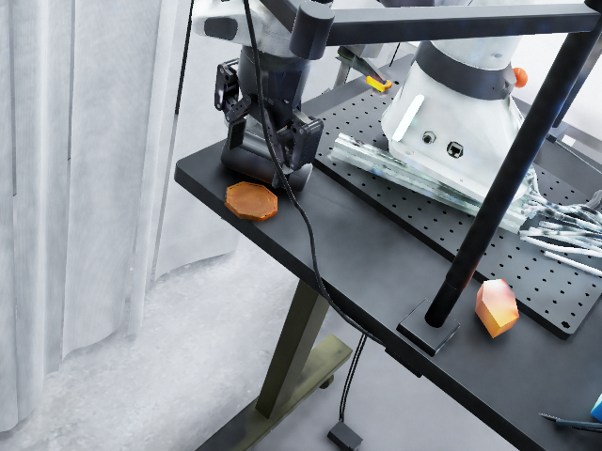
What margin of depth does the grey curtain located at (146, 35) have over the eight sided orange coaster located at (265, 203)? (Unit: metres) 0.282 m.
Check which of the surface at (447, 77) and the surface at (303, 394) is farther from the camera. The surface at (303, 394).
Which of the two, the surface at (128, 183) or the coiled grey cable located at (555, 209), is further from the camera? The surface at (128, 183).
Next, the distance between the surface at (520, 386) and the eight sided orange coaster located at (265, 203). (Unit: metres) 0.361 m.
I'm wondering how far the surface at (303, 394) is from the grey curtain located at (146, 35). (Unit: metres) 0.856 m.
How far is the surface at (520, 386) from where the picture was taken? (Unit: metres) 0.770 m.
